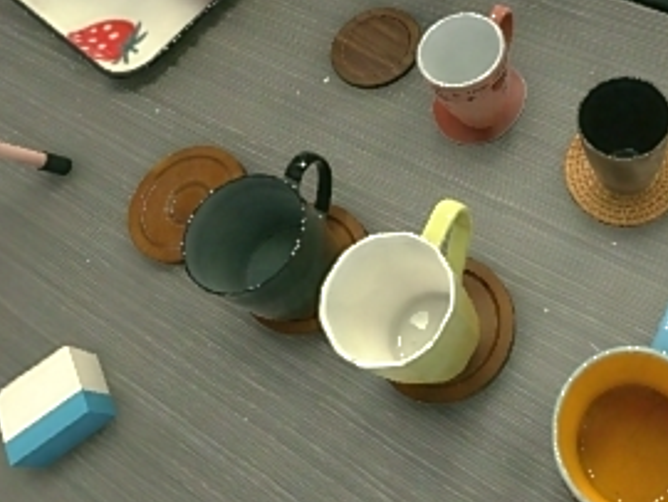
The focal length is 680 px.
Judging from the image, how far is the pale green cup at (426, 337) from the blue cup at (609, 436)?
0.146 metres
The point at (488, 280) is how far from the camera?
0.516 metres
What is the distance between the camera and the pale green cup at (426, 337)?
0.516 metres
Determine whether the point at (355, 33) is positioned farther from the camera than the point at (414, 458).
yes
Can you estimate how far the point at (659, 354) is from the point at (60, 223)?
0.557 metres
